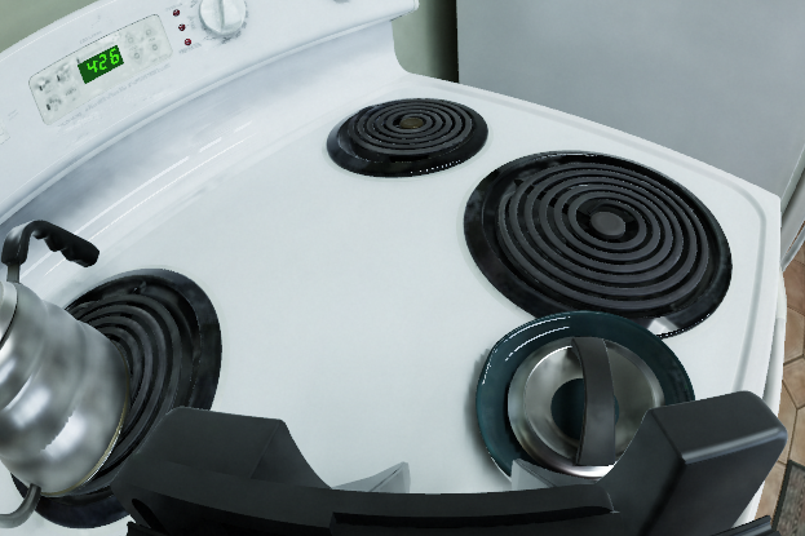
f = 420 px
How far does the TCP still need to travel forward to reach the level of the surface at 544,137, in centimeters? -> about 37.6 cm
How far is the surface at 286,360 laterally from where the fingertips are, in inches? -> 4.5 in to the left
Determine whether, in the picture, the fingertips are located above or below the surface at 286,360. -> below
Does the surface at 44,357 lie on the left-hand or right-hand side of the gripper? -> left
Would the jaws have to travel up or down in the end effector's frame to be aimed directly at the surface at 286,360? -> down
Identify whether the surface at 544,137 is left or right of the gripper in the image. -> right
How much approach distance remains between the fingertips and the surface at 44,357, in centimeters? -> about 1.8 cm
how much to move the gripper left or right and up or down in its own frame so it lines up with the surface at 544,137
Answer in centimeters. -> 10.7 cm to the right and 8.9 cm up
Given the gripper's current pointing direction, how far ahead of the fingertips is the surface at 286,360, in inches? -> about 4.3 in
